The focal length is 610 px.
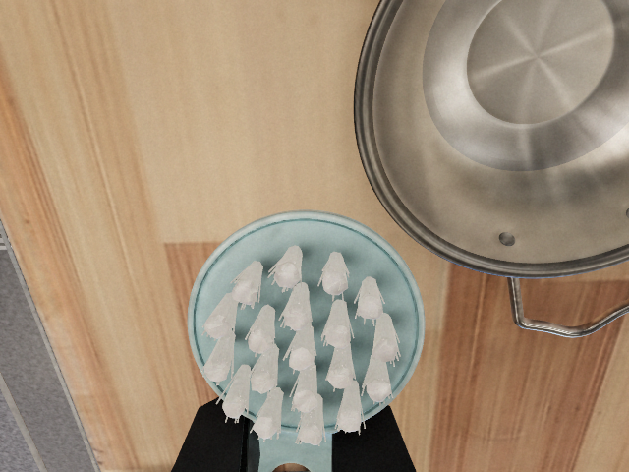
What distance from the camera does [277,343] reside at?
10.7cm

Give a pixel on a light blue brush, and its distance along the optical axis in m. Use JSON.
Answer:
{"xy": [263, 315], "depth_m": 0.099}

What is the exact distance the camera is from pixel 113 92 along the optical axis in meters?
0.165

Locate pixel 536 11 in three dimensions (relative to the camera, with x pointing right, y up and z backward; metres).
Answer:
(0.054, 0.055, -0.149)

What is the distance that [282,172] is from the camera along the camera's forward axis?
0.178 m

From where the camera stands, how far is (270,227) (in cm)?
10.2

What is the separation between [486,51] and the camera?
155mm

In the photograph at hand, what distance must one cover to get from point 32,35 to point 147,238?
66mm

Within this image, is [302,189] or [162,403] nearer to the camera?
[302,189]

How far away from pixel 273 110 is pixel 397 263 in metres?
0.080

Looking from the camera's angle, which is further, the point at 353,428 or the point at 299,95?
the point at 299,95

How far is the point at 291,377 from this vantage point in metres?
0.108

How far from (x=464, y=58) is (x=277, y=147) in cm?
5.6

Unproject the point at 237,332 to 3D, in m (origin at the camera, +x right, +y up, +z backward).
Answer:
(-0.013, -0.017, -0.107)

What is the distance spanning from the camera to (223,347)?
0.099 metres

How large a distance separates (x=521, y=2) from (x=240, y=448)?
4.76 inches

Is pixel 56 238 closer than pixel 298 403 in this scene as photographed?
No

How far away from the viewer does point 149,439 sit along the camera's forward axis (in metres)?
0.248
